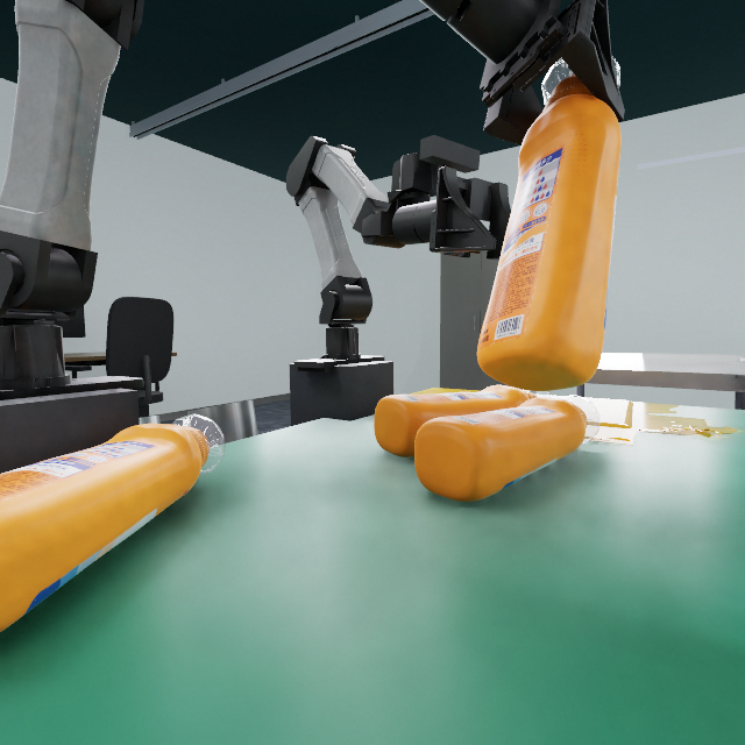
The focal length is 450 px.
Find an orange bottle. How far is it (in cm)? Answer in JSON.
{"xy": [566, 268], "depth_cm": 30.8}
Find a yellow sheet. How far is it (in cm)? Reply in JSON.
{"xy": [622, 425], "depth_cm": 70.2}
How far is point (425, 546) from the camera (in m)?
0.32
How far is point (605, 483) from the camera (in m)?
0.45
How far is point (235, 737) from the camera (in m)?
0.17
